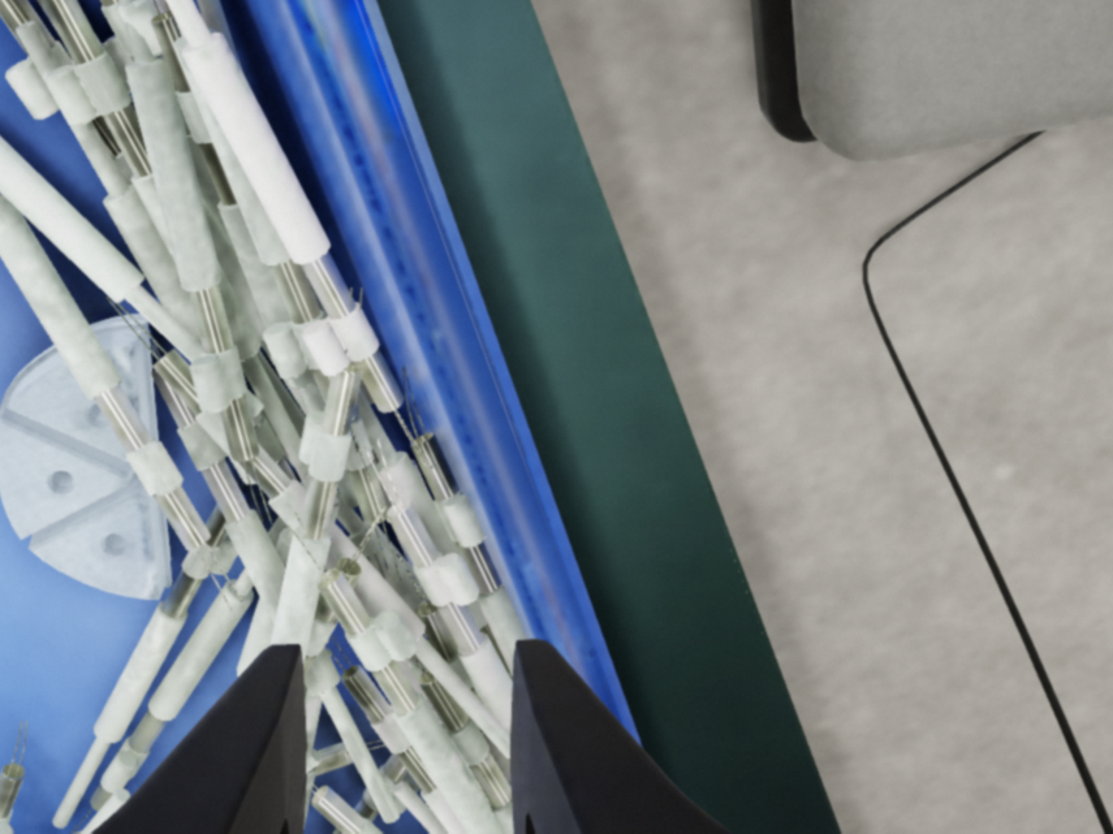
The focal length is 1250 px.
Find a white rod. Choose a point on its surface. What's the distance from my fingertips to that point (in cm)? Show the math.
Where the fingertips would meet: pixel (409, 697), depth: about 11.3 cm
White rod: pixel (185, 201), depth: about 14.1 cm
Ahead = object depth - fingertip depth = 14.1 - 11.3 = 2.8 cm
Right of the fingertips: about -2.8 cm
Down from the fingertips: about -4.8 cm
Straight-line distance = sqrt(ahead^2 + right^2 + down^2) = sqrt(2.8^2 + (-2.8)^2 + (-4.8)^2) = 6.2 cm
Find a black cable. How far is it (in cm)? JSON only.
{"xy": [1032, 652], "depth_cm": 57.2}
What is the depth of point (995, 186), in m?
0.933
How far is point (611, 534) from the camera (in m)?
0.189
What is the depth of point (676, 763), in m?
0.211
